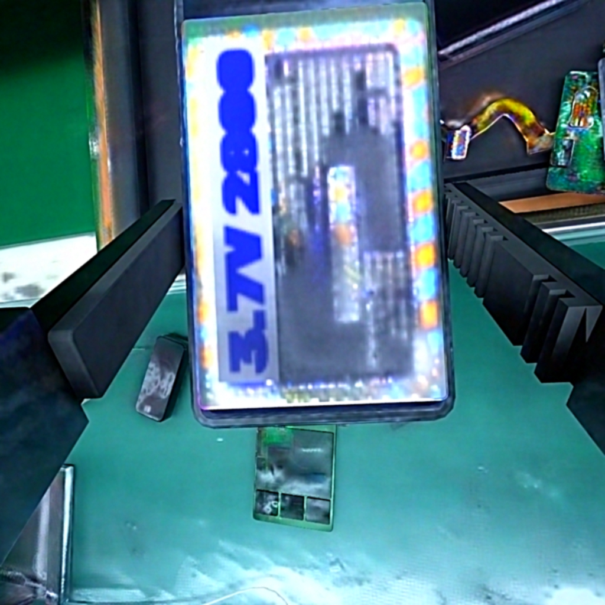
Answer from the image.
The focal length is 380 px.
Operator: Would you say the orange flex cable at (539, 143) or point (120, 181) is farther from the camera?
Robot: point (120, 181)
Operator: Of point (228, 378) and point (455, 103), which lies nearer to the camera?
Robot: point (228, 378)
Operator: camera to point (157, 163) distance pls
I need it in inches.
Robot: 9 inches
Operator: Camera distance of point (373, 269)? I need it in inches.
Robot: 3 inches
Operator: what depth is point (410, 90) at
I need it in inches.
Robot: 3 inches
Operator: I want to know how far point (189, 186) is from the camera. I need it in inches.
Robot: 3 inches
